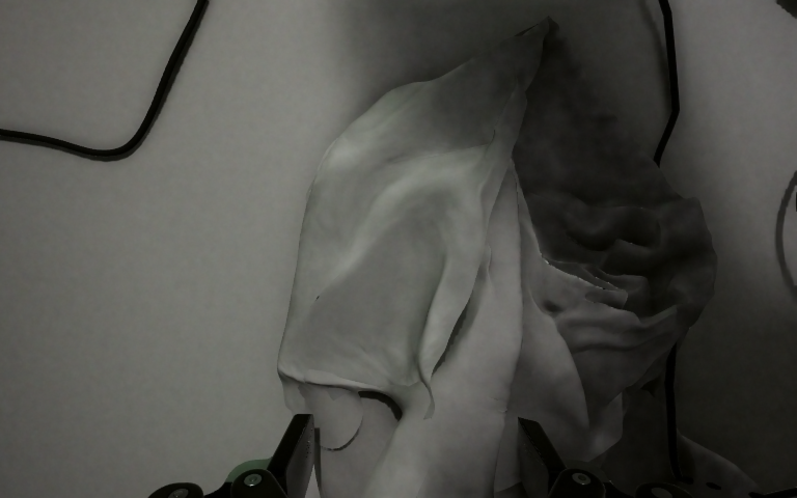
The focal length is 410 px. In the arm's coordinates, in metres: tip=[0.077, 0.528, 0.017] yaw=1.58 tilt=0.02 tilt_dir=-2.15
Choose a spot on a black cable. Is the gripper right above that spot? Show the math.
Black cable: at (29, 136)
Where the gripper would land: (410, 360)
Error right in the picture ≈ -0.209 m
Error up in the picture ≈ 0.128 m
Picture right, in the arm's axes = (cos(yaw), sin(yaw)) = (cos(1.58), sin(1.58)) = (-0.009, 1.000)
Picture up, in the arm's axes = (-sin(yaw), cos(yaw)) = (-1.000, -0.009)
Move = error right × picture right + error up × picture up = -0.209 × (-0.009, 1.000) + 0.128 × (-1.000, -0.009) = (-0.126, -0.210) m
New position = tip + move = (0.077, 0.528) + (-0.126, -0.210) = (-0.049, 0.318) m
Distance to move = √((-0.126)² + (-0.210)²) = 0.245 m
Lined up (within 0.02 m)? 0.245 ≥ 0.02, so no
